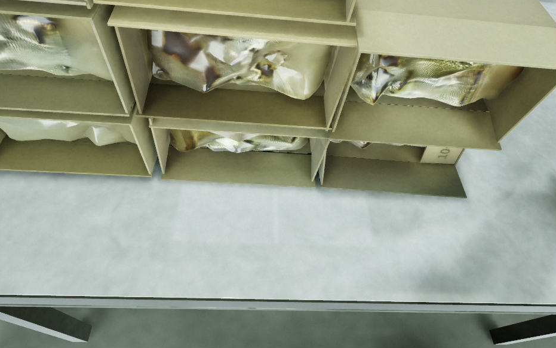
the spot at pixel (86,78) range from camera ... 0.31 m.
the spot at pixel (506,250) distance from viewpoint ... 0.37 m.
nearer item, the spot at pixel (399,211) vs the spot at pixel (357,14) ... The spot at pixel (357,14).
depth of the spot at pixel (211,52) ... 0.27 m.
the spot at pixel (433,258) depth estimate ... 0.36 m.
